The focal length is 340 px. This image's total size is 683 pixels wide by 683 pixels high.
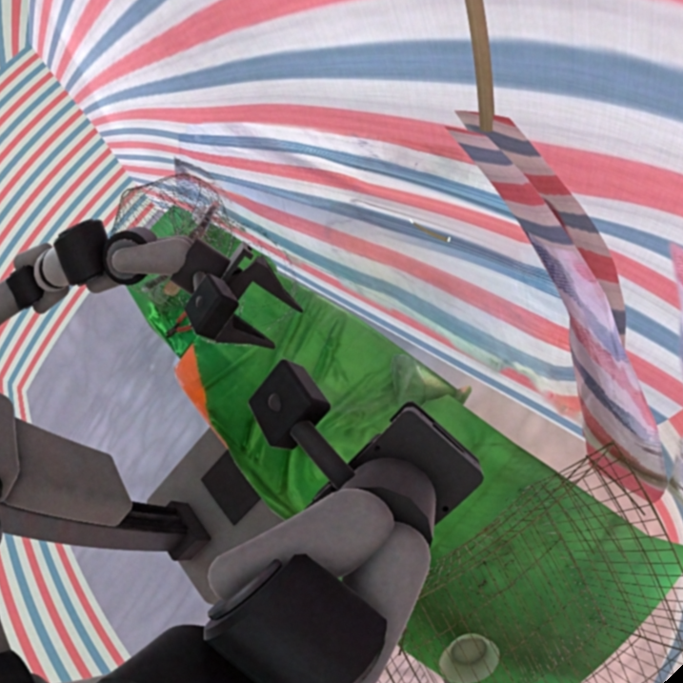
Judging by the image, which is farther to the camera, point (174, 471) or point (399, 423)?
point (174, 471)

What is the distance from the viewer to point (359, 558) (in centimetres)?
12.2

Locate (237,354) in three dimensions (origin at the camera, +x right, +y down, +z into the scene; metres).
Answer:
(-0.286, 0.038, 0.907)

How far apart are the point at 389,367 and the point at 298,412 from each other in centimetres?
57.8

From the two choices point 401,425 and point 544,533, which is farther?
point 544,533

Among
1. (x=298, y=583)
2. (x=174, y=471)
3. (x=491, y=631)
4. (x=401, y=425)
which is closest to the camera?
(x=298, y=583)

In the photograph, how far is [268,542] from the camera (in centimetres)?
11.6

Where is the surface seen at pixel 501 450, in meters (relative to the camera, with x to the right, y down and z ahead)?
(0.288, 0.197, 0.547)

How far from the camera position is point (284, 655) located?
0.076m

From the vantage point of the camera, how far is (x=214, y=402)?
0.857 m

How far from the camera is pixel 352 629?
0.292ft

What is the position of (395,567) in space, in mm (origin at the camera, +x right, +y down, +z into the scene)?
(23, 94, 119)

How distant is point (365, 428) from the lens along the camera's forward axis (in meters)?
0.699

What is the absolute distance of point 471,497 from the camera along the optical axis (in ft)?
1.728

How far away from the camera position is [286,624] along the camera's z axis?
0.083 m

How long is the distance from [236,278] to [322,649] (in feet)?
1.035

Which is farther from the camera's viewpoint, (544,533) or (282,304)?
(282,304)

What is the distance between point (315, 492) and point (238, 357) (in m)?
0.424

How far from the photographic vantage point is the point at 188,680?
0.214ft

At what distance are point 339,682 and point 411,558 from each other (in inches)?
2.42

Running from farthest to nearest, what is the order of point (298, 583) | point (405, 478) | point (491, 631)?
point (491, 631), point (405, 478), point (298, 583)

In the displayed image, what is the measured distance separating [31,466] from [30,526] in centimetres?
18.8

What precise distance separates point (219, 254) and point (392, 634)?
1.144 feet
